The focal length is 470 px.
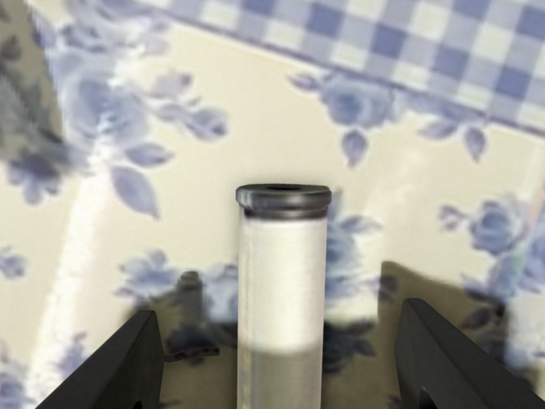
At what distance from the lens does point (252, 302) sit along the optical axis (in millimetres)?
97

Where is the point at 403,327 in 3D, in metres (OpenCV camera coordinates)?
(0.023, 0.022, 0.083)

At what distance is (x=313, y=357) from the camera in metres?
0.099

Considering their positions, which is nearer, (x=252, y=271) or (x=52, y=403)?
(x=52, y=403)

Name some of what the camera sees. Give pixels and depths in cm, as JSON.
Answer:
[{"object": "white cylinder", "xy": [283, 327], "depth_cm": 9.5}]

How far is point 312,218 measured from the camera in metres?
0.094

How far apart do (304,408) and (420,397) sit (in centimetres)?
3.3

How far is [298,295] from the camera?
0.095 metres

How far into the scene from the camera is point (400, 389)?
3.33 inches

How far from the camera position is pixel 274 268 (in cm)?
9.4

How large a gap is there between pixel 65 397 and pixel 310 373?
0.179ft

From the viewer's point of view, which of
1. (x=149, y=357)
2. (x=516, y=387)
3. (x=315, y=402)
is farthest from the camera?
(x=315, y=402)

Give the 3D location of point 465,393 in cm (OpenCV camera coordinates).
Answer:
(2.4, 2.3, 5.7)

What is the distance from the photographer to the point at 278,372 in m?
0.097

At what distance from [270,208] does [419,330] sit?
0.116 ft

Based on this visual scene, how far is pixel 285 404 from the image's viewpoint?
9.8cm

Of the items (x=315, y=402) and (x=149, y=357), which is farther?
(x=315, y=402)
